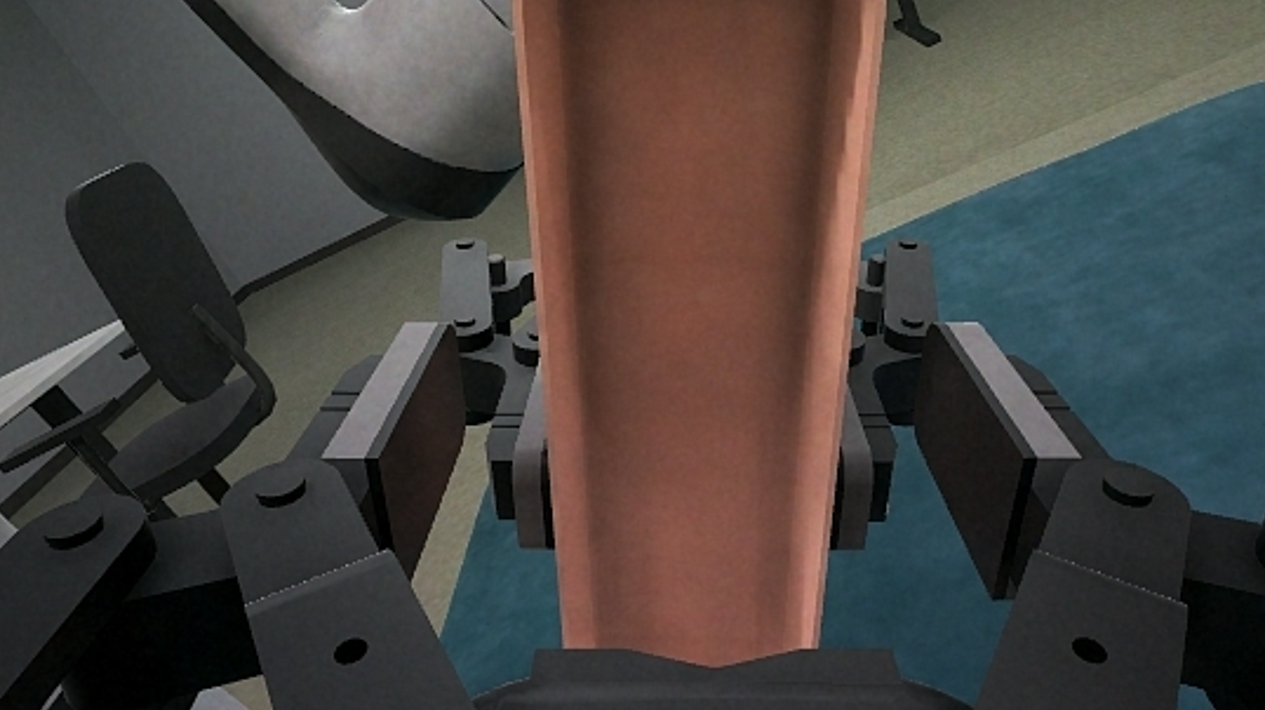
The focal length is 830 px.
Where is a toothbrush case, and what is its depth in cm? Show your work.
Location: (647, 121)
Opposite edges: (534, 287), (855, 287)
Size in pixels = 855 - 534 = 321 px
Physical size ~ 4.6 cm
Distance = focal length * physical size / size in pixels = 830 * 4.6 / 321 = 11.9 cm
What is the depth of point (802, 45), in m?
0.125
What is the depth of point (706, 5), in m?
0.123
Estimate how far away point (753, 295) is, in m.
0.143
